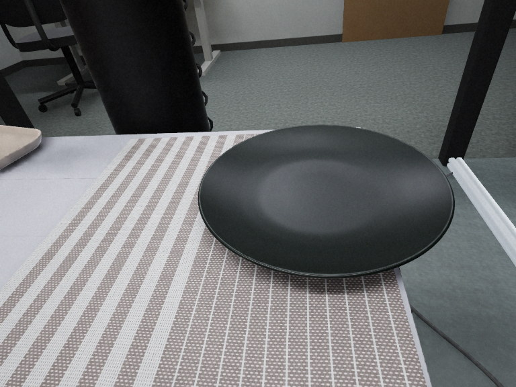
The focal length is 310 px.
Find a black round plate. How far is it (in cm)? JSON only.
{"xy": [362, 192], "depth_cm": 27.6}
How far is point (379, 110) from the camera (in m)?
1.789
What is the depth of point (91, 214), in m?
0.305
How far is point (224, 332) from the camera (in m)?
0.198
